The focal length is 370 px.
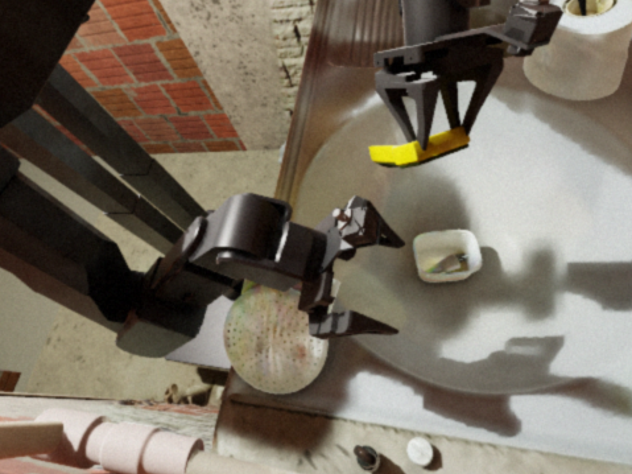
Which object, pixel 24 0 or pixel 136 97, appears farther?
pixel 136 97

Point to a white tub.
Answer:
[467, 243]

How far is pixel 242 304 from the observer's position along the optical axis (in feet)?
1.549

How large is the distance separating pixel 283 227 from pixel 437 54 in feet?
0.686

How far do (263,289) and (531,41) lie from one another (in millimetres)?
362

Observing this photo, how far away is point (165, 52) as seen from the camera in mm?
1399

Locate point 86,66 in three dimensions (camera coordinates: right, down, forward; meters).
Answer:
(-1.001, -0.738, 1.514)

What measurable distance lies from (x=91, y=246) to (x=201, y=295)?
15.1cm

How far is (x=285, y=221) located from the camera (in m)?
0.359

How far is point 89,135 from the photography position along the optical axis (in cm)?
65.4

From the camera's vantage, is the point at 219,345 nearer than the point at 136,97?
Yes

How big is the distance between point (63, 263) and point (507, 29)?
49.5 cm

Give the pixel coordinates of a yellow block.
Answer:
(407, 160)

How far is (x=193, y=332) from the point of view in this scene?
19.07 inches

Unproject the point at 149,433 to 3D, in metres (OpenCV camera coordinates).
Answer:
(-0.141, 0.166, 0.309)

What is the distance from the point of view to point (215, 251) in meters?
0.346

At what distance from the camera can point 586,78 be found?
0.537 meters

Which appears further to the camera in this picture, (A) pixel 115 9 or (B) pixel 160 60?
(B) pixel 160 60

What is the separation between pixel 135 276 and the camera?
1.850 ft
